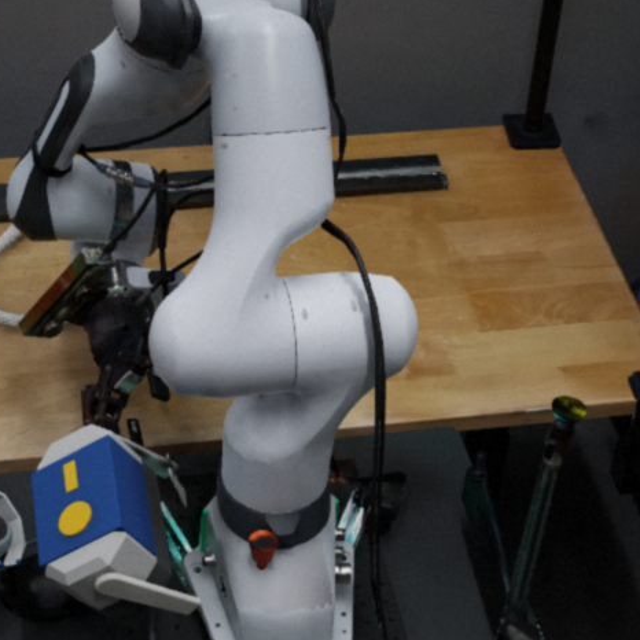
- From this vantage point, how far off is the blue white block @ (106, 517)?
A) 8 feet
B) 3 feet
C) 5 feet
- C
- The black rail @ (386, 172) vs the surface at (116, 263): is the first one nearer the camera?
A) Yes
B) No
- B
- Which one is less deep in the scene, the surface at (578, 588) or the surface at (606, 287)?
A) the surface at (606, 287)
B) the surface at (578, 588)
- A
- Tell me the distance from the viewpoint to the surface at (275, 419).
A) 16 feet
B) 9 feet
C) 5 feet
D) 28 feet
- C
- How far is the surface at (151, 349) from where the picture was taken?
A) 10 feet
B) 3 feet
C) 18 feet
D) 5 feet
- D
